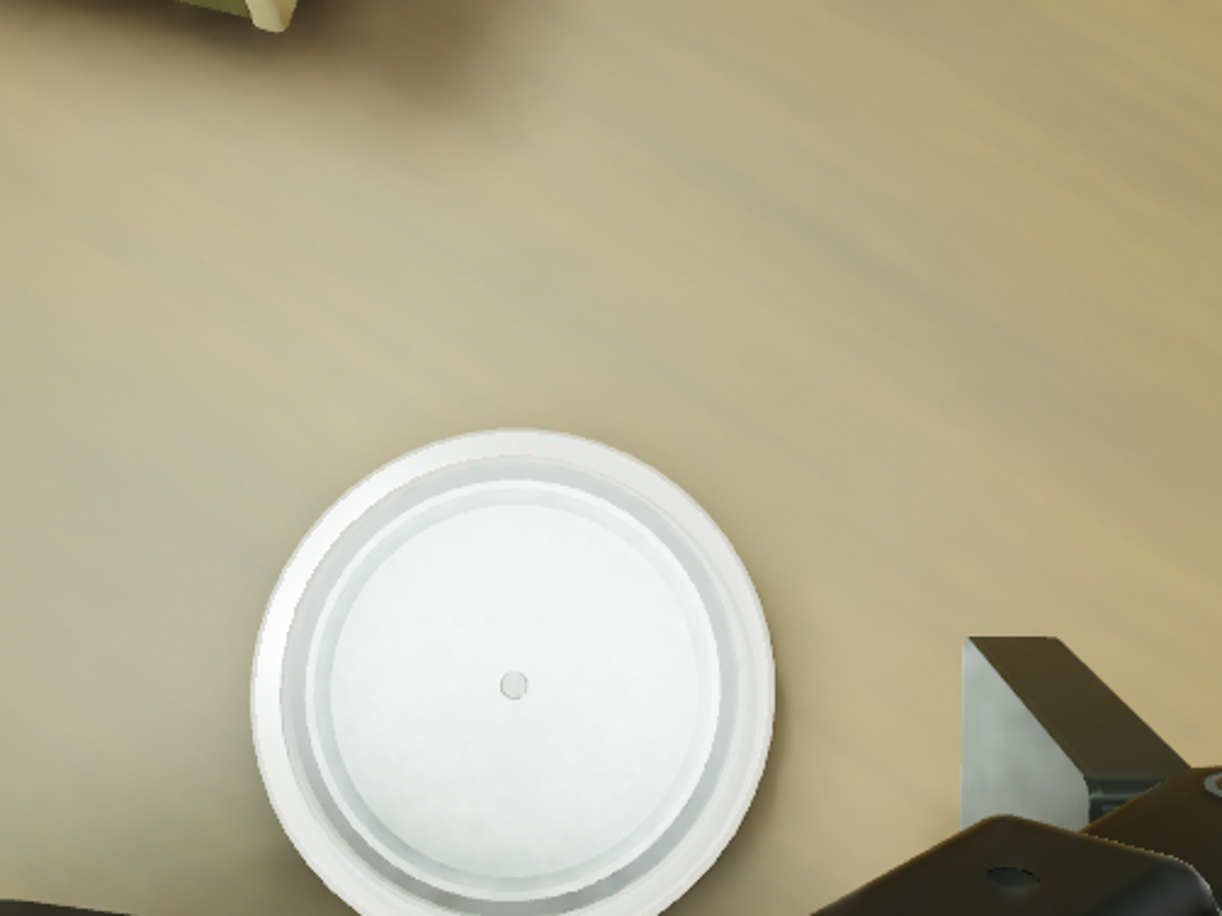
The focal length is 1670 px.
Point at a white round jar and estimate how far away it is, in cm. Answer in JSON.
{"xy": [433, 671], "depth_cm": 23.1}
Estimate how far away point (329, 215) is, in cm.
27.2
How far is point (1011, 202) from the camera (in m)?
0.27
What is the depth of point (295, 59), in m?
0.28
